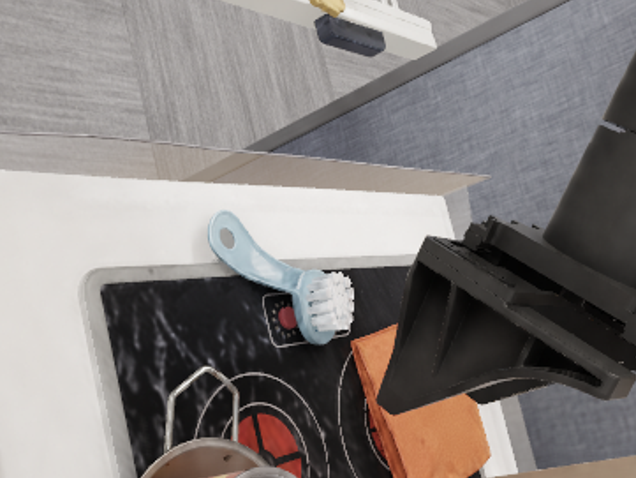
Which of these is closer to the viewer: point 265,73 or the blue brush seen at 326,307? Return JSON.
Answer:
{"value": "blue brush seen at 326,307"}
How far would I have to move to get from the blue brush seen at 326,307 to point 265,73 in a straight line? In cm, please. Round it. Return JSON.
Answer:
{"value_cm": 118}
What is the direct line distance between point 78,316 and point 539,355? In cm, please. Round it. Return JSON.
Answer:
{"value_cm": 19}
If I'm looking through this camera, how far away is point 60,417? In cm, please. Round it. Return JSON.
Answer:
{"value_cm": 34}
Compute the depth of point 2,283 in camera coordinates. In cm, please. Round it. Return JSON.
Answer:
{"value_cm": 34}
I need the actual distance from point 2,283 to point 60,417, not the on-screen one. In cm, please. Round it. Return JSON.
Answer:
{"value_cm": 6}
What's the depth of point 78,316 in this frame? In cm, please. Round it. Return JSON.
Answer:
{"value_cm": 36}
